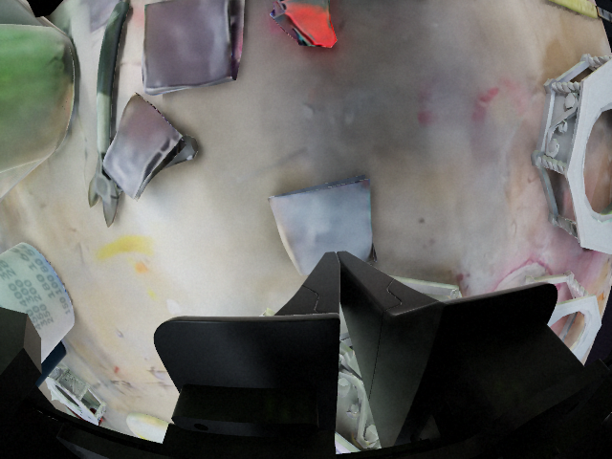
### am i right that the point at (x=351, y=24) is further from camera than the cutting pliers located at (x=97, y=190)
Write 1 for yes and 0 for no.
0

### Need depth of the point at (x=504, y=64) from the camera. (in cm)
10.5 cm

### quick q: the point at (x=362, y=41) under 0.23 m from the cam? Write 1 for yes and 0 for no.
1

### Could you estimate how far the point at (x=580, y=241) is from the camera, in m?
0.102 m

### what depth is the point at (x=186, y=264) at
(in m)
0.174 m

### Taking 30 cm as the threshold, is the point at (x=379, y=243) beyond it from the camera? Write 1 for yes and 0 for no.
0

